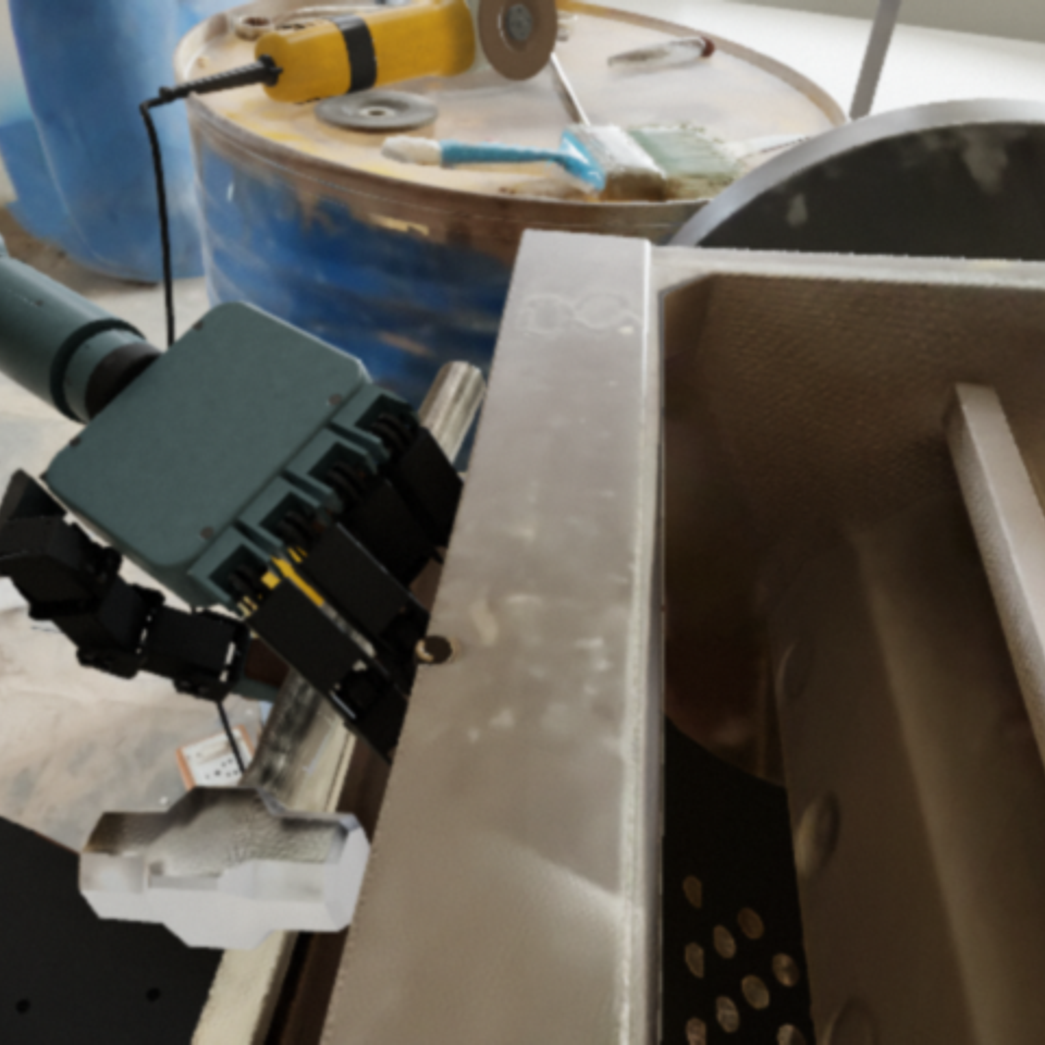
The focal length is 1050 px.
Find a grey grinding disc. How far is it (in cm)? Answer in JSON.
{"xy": [403, 114], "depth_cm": 89.3}
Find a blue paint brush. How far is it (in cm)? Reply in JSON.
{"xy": [702, 162], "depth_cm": 80.8}
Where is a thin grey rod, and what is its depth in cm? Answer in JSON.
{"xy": [889, 11], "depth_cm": 183.5}
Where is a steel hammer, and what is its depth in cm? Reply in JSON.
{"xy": [188, 867], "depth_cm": 35.3}
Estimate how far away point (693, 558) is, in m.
0.63
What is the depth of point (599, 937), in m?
0.24
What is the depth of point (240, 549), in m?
0.36
